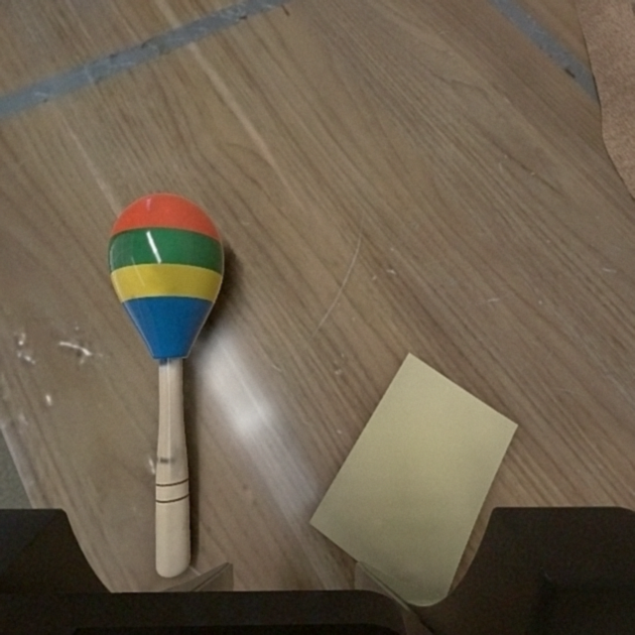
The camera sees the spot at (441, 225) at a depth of 0.246 m.
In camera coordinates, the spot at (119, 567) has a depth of 0.185 m.
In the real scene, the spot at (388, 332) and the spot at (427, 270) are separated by 0.050 m, point to point.
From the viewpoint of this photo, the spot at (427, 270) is 0.237 m away.
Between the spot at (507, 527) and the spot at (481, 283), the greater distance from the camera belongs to the spot at (481, 283).
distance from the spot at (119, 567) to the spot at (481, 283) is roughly 0.258 m
